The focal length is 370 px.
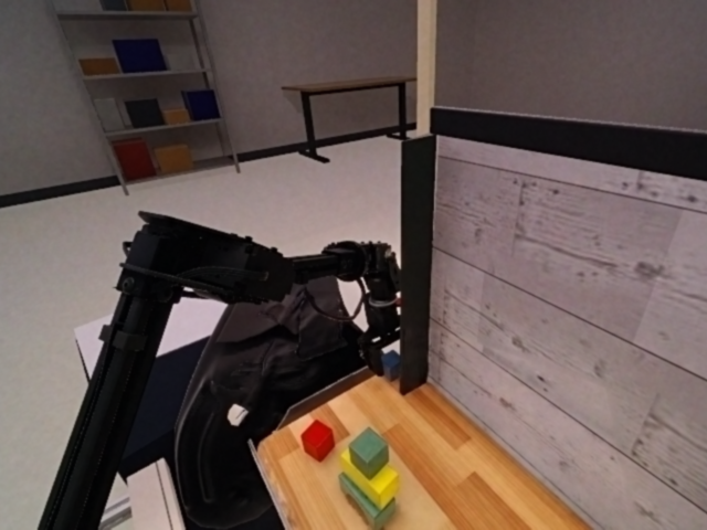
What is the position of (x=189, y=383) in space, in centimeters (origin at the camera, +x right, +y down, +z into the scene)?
(-27.9, 20.4, 65.0)

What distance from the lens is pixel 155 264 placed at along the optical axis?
20.9 cm

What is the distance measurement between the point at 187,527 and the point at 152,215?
676 millimetres

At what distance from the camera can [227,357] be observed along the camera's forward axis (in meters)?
0.640

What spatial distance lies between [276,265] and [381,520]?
1.000 feet

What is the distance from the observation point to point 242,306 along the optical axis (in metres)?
0.752

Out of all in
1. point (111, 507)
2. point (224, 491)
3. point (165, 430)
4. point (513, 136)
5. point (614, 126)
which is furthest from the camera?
point (224, 491)

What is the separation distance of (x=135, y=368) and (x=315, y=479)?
0.297m

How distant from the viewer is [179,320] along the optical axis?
0.808 meters

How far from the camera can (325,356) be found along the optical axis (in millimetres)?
691

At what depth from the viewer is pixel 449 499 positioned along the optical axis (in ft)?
1.288

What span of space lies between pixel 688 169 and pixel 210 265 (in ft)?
0.922

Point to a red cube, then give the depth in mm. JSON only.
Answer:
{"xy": [315, 434], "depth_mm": 447}

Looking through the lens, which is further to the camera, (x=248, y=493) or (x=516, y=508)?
(x=248, y=493)

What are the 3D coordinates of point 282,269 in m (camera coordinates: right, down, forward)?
(-0.045, 0.003, 0.237)

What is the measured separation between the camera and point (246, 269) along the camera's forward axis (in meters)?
0.210

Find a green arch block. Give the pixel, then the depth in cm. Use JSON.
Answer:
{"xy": [367, 505], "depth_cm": 37.2}

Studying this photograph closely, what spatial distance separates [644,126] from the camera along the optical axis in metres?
0.211

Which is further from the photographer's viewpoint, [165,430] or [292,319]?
[292,319]
